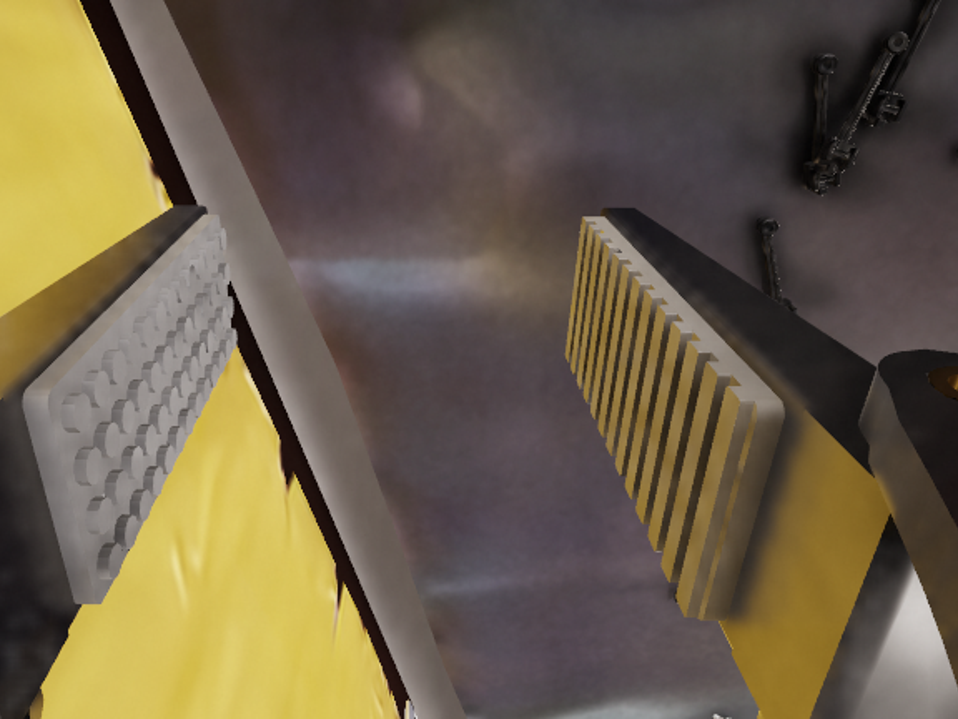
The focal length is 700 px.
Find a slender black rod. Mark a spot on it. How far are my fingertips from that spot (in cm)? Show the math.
Where the fingertips would meet: pixel (401, 283), depth ≈ 10.6 cm
Slender black rod: pixel (809, 182), depth ≈ 26.8 cm
Ahead = object depth - fingertip depth = 26.8 - 10.6 = 16.2 cm
Right of the fingertips ≈ 16.0 cm
Down from the fingertips ≈ -5.6 cm
Straight-line distance = √(ahead² + right² + down²) = √(16.2² + 16.0² + (-5.6)²) = 23.4 cm
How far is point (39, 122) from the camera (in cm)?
21.9
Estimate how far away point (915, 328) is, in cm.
29.9
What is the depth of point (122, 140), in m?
0.271
